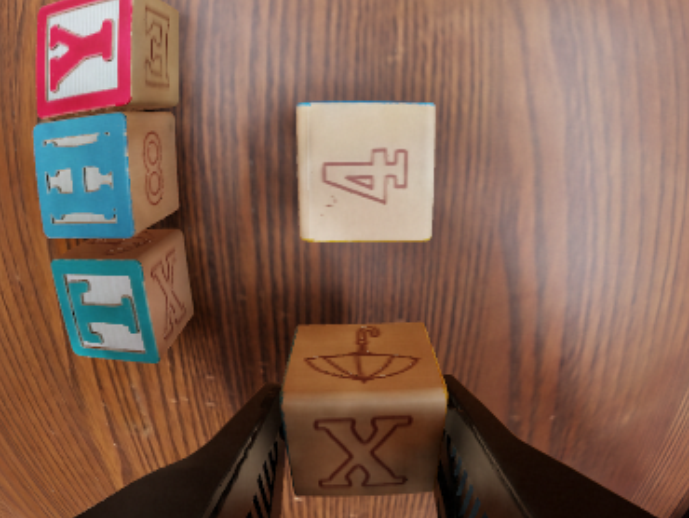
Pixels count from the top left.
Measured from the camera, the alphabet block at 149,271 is 9.7 cm away.
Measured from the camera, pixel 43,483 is 16.8 cm away.
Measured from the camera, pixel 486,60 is 10.4 cm away.
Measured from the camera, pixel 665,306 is 13.1 cm away.
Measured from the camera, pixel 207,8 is 9.9 cm away.
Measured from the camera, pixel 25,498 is 17.6 cm away.
